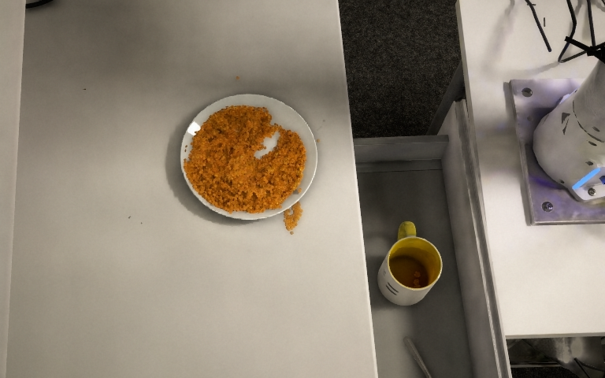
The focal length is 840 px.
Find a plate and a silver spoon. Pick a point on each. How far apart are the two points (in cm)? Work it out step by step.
Plate: at (239, 118), depth: about 118.5 cm
Silver spoon: at (407, 342), depth: about 128.8 cm
Gap across the image: about 41.9 cm
Depth gap = 128.8 - 118.5 = 10.3 cm
Total distance = sqrt(gap across the image^2 + depth gap^2) = sqrt(41.9^2 + 10.3^2) = 43.1 cm
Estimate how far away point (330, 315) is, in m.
1.098
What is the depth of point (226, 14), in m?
1.256
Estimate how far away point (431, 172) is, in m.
1.399
